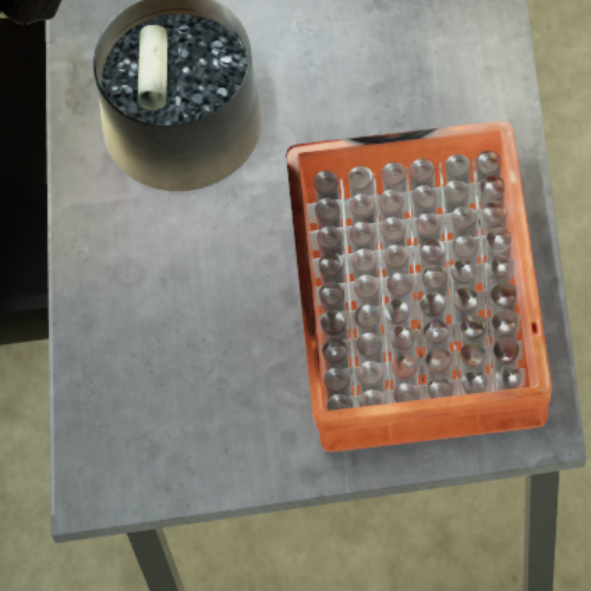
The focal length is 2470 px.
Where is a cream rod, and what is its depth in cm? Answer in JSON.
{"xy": [156, 59], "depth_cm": 333.3}
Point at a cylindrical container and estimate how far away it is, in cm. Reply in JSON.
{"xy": [127, 144], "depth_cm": 336.0}
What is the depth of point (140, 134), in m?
3.312
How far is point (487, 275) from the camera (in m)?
3.274
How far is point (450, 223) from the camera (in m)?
3.354
